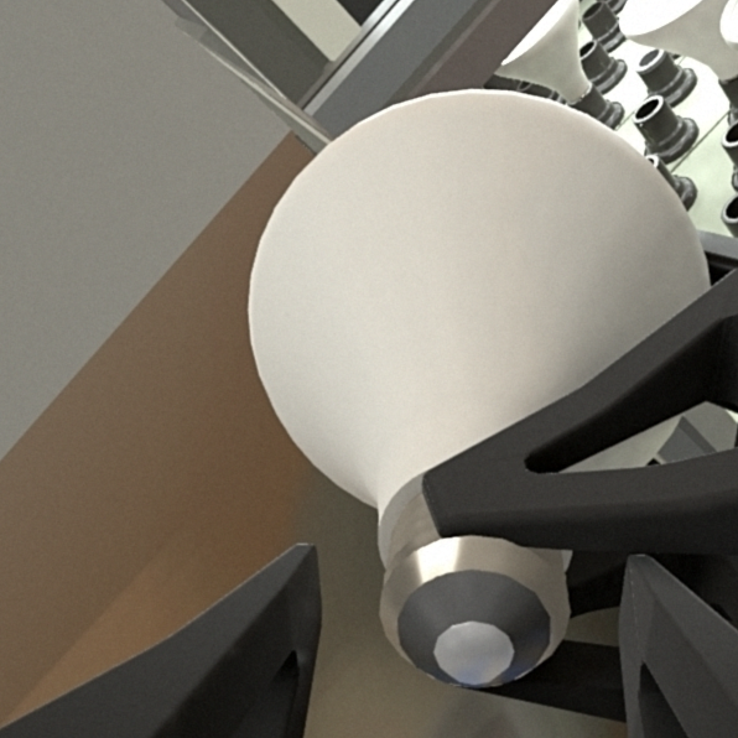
Q: How far does the spot at [410, 268] lie from the point of view of this shot? Round it.
A: About 16 centimetres from the camera.
Q: Let me know the depth of the spot at [524, 577]. Round it.
A: The camera is 11 centimetres from the spot at [524, 577].
Q: How far away does the spot at [311, 572] sit from the point where this was shot? Round it.
A: Roughly 11 centimetres.
Q: The spot at [488, 50] or the spot at [623, 368]: which one is farther away from the camera?
A: Farther: the spot at [488, 50]
Q: Has the spot at [624, 13] got more than 30 centimetres of space between it and the camera? Write 1 for yes and 0 for no.
A: 1
Q: What is the true 3D distance from the spot at [410, 268] to the spot at [623, 368]? Round it.
A: That's roughly 5 centimetres.
